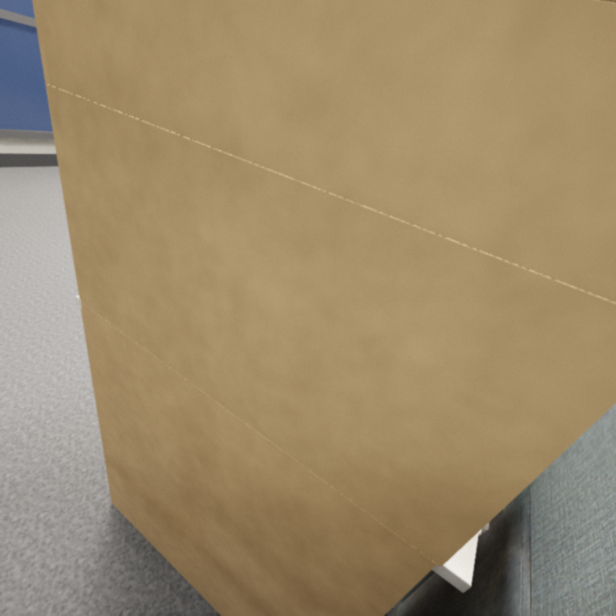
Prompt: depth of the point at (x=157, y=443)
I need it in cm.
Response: Around 58.0 centimetres.

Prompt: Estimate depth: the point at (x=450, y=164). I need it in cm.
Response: Around 20.5 centimetres.

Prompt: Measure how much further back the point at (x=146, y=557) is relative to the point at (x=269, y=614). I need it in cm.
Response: Around 19.9 centimetres.

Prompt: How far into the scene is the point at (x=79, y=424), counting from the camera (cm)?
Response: Around 102.5 centimetres.

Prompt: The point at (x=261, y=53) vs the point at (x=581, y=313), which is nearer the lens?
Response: The point at (x=581, y=313).

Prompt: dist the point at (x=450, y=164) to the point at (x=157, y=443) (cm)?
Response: Around 61.0 centimetres.

